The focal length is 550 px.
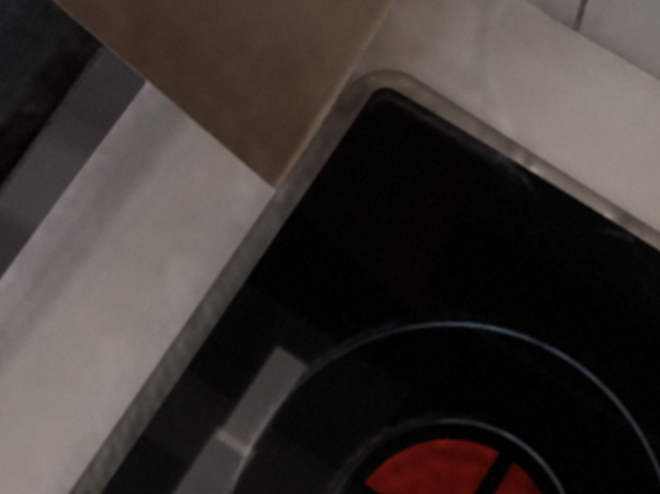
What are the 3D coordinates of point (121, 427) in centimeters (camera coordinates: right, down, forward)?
(-4.8, 4.5, 14.7)

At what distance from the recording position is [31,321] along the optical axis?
0.541 feet

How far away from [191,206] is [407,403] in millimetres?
77

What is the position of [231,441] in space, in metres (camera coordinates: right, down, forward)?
(-0.022, 0.048, 0.139)

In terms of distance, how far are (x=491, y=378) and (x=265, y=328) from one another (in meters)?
0.057

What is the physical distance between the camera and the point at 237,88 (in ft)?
0.396

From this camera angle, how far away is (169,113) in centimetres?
16.8

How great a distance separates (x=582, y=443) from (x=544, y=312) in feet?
0.106

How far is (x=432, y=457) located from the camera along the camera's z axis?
12.5cm

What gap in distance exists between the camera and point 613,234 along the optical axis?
4.90 inches

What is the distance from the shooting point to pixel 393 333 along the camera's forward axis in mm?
134

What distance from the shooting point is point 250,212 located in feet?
0.511

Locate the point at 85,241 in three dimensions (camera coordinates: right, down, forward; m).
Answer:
(-0.059, 0.001, 0.166)

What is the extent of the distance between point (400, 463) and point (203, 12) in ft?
0.324

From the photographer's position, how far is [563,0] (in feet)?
0.450

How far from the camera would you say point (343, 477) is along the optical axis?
130 millimetres
